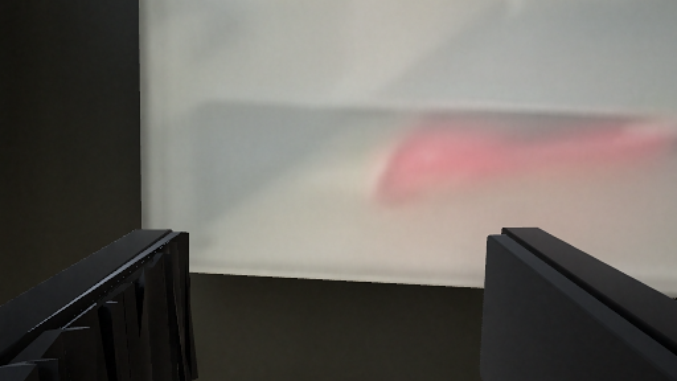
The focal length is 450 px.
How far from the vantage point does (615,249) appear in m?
0.134

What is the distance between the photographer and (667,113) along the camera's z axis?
0.128 meters

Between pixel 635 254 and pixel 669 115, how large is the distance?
0.041 m

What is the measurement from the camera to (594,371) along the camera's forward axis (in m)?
0.047

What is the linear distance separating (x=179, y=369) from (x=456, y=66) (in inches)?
3.96

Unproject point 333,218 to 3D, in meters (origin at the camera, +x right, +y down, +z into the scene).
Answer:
(-0.001, 0.008, 0.132)

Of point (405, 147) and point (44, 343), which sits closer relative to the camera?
point (44, 343)

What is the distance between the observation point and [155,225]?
0.434 feet

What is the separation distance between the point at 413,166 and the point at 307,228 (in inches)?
1.40

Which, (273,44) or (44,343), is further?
(273,44)

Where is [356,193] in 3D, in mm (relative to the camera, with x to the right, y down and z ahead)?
(5, 1, 131)

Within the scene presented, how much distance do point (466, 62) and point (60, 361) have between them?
11.5 centimetres

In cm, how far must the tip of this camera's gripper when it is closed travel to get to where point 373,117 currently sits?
6.3

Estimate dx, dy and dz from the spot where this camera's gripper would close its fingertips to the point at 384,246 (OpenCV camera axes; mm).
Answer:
(13, -4, 52)

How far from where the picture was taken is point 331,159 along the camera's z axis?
0.424 feet

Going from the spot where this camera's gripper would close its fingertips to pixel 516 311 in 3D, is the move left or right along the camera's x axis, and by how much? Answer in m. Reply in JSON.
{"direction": "right", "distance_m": 0.026}

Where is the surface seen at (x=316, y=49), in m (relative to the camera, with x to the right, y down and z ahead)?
(-0.006, -0.039, 0.124)

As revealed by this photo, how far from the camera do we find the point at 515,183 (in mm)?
131

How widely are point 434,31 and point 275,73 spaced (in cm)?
4.5

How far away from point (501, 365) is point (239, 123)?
90mm

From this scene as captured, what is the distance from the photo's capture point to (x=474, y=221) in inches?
5.22

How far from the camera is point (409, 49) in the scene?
0.409ft

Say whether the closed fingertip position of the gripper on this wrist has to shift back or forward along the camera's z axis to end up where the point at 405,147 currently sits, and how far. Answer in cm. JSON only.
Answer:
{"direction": "forward", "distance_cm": 4.7}

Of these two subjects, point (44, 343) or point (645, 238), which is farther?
point (645, 238)

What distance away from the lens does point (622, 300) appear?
49mm
